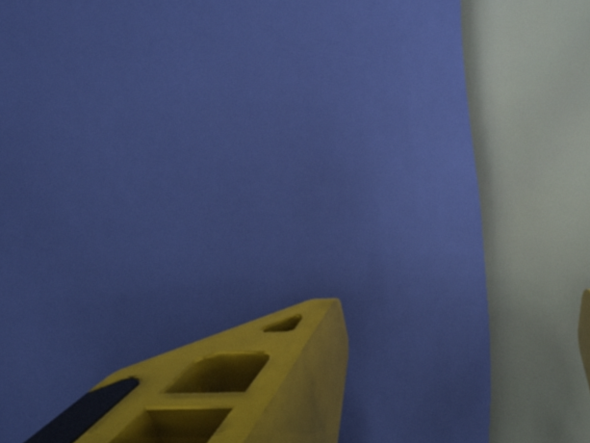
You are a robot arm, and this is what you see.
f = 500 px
Question: How much distance separates the camera from the spot at pixel (305,310) in cm?
Answer: The depth is 8.8 cm.

Question: What's the depth to the spot at pixel (424,74) in cm?
Answer: Maybe 10.3 cm.

Question: Relative to the camera, is the spot at pixel (46,277) nearer than the spot at pixel (169,54)?
Answer: no

Question: Along the viewing direction, how far away is the spot at pixel (257,372) in cm?
Answer: That's 7.8 cm.

Question: Let me know the depth of the spot at pixel (22,176). Measure in cm.
Answer: About 13.7 cm from the camera.

